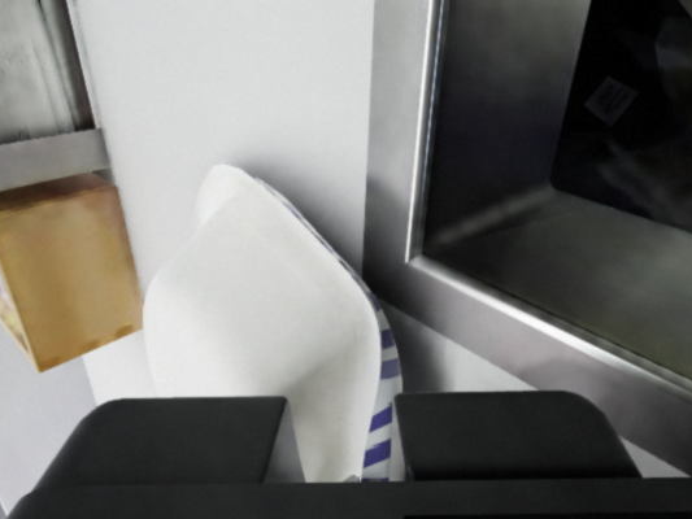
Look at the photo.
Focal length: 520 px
<question>Is pixel (606, 396) nearer to the camera than the small white packet seen at (604, 96), or the other way round?</question>
<answer>pixel (606, 396)</answer>
<question>Depth of the metal napkin holder seen at (87, 143) from the viewer? A rough figure will do.</question>
<answer>26cm</answer>
<question>Pixel (649, 40) further away than pixel (323, 284)? (yes/no)</question>
<answer>yes</answer>
<question>what is distance between the metal napkin holder seen at (87, 143) and the small white packet seen at (604, 96)
A rough figure will do.</question>
<answer>34cm</answer>
<question>Quick one: depth of pixel (438, 234)? A rough figure will do.</question>
<answer>14cm</answer>
<question>closest to cam between pixel (283, 271) and pixel (153, 304)?</question>
<answer>pixel (283, 271)</answer>
<question>what depth is pixel (307, 354) at
A rough figure will do.</question>
<answer>14cm</answer>
